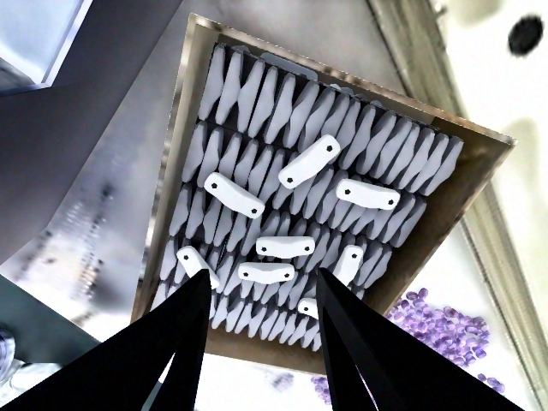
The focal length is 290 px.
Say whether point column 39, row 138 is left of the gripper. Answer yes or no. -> Yes
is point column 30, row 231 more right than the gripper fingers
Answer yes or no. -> No
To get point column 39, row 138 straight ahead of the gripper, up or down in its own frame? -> Up
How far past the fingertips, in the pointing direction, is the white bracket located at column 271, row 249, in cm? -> Around 2.7 centimeters
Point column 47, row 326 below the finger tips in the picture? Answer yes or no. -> Yes
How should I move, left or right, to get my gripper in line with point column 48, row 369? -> Left
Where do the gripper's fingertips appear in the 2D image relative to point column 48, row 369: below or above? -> Above
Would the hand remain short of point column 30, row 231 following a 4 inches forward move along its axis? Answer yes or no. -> No
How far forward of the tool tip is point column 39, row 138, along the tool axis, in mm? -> Around 12 millimeters
